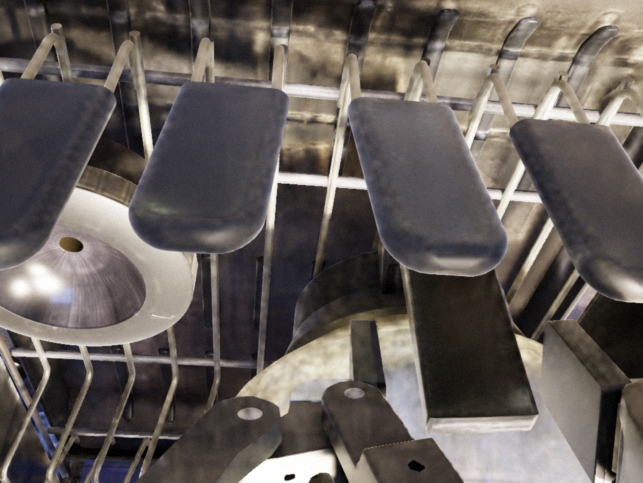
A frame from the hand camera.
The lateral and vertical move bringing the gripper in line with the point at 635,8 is 7.5 centimetres to the right and 8.9 centimetres up.
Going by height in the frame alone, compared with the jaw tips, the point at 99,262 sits higher.
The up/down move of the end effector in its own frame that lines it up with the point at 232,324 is 8.8 centimetres down.
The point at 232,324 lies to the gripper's left.
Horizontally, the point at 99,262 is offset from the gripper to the left.
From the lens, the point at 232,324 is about 40.9 centimetres away.
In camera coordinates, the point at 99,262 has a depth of 24.0 centimetres.
